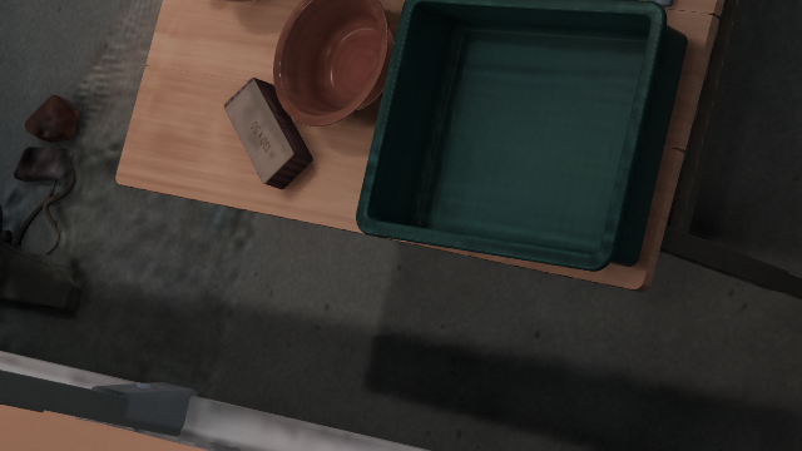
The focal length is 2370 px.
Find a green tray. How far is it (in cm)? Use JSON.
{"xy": [572, 110], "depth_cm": 242.5}
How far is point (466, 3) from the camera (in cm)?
244.7
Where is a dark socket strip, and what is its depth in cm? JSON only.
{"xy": [46, 287], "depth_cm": 352.2}
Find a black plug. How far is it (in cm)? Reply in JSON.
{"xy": [41, 163], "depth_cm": 358.7}
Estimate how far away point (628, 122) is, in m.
2.38
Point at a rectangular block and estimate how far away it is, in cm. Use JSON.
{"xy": [248, 114], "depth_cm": 267.8}
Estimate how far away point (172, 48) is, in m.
2.83
